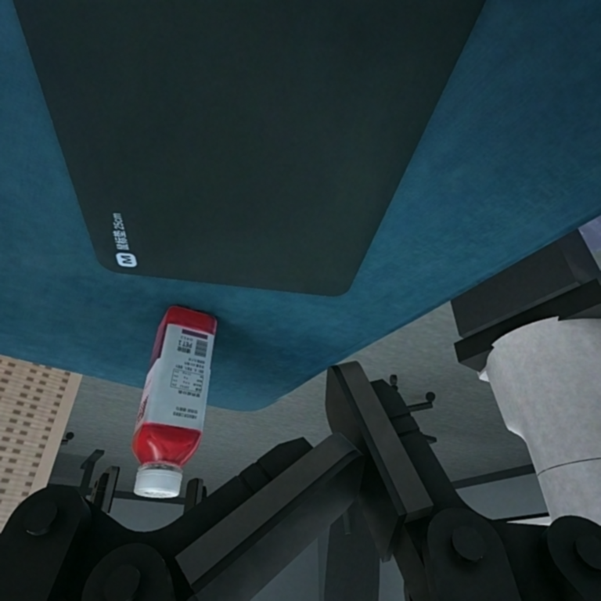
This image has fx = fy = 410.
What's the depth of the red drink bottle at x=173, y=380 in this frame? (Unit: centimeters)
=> Roughly 40.6 cm from the viewpoint.
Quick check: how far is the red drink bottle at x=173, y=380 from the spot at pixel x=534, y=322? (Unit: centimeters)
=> I get 38.2 cm.
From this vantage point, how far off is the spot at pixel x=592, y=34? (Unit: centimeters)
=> Approximately 23.4 cm.
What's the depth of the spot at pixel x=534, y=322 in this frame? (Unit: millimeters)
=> Around 446 mm.
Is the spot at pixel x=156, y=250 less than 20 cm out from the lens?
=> no
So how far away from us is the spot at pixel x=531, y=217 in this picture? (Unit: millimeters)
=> It's 349 mm away.
